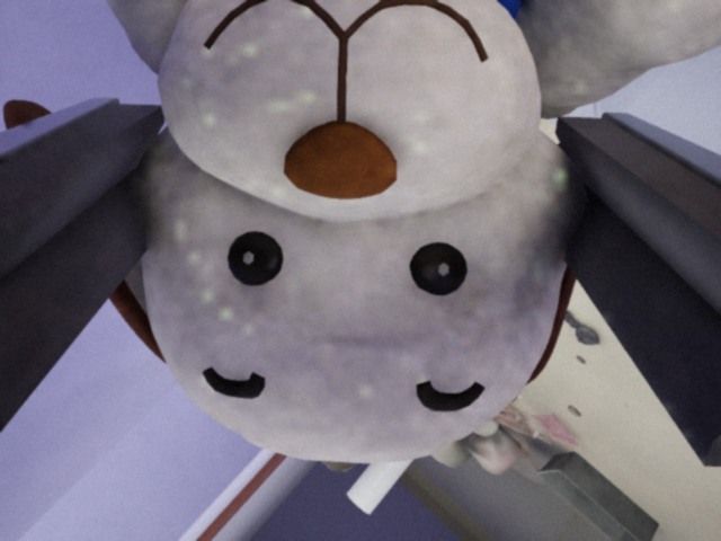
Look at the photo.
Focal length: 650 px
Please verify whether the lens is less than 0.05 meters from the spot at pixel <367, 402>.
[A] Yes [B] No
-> B
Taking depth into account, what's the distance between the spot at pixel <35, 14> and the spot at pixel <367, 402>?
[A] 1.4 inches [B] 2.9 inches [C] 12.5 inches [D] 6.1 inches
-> C
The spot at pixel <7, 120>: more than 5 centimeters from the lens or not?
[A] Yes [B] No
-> A
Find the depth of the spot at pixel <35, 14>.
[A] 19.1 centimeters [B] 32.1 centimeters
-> B
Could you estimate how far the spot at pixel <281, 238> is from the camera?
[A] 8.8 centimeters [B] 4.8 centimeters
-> A
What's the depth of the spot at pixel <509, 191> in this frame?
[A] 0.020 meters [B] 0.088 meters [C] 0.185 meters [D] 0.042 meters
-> B
